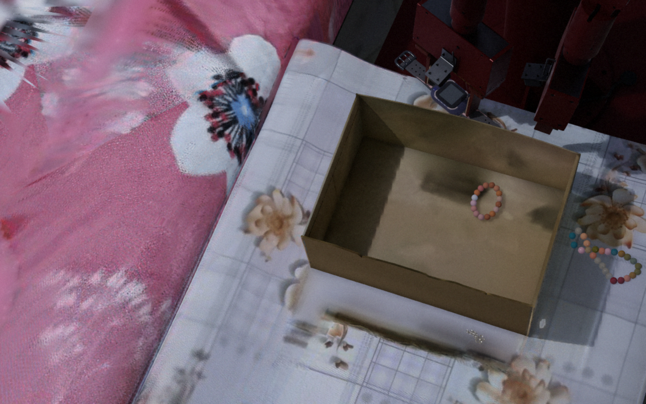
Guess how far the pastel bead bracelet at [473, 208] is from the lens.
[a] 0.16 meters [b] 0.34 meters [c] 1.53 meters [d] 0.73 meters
c
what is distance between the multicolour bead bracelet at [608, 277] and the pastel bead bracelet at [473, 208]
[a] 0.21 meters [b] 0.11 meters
a
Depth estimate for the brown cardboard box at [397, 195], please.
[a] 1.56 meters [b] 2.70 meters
a
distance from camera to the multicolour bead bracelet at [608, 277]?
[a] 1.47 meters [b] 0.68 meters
a
